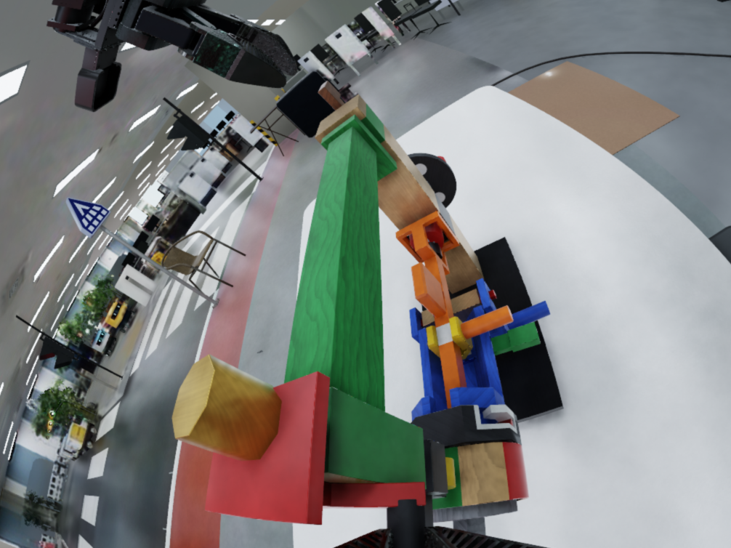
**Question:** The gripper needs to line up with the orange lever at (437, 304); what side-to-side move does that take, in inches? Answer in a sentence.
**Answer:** The side-to-side move that centers the gripper on the orange lever at (437, 304) is 1.6 inches right.

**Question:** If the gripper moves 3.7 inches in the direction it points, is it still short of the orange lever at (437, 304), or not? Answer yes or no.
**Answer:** Yes.

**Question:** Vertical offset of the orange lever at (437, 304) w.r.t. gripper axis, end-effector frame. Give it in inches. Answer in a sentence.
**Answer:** From the hand camera's perspective, the orange lever at (437, 304) is offset from the gripper centerline by 3.9 inches up.

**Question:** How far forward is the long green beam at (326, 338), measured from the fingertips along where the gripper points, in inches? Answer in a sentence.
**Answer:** The along-axis distance from the fingertips to the long green beam at (326, 338) works out to 0.6 inches.

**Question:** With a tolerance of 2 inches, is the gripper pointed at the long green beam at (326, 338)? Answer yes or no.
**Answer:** No.

